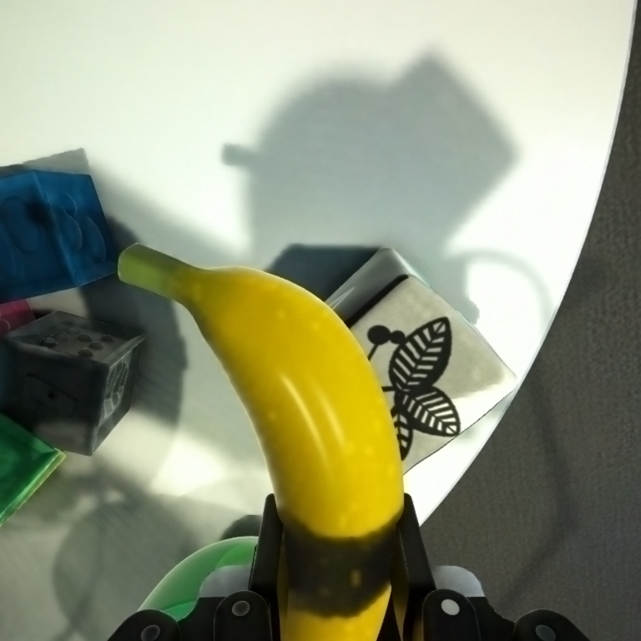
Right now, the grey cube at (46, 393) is 6.7 in from the gripper tips.
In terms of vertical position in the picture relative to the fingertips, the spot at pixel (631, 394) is further up.
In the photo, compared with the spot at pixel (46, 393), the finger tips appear lower.
